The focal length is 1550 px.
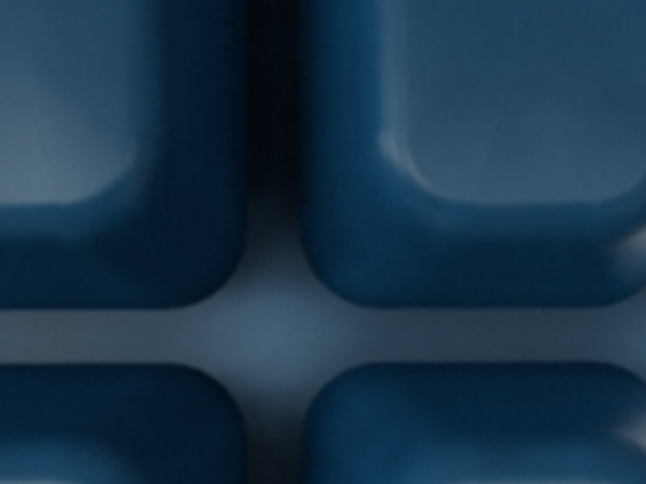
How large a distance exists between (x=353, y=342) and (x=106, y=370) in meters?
0.018

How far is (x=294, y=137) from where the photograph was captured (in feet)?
0.365

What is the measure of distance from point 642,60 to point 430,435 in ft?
0.082

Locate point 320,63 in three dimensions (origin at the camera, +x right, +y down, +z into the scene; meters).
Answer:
(0.000, -0.012, 0.103)

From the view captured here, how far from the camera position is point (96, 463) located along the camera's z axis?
0.290 ft

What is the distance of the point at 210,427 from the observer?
0.337 feet

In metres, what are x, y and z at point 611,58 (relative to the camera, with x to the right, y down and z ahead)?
(0.017, -0.011, 0.089)

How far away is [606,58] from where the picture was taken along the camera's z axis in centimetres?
8.9

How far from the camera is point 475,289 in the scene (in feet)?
0.340

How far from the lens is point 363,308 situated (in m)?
0.111

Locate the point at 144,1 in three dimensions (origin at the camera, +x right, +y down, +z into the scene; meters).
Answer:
(-0.010, -0.014, 0.089)

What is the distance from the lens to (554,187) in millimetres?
89

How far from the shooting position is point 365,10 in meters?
0.091

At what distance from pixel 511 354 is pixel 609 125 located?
0.026m

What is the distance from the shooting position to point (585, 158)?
89 millimetres
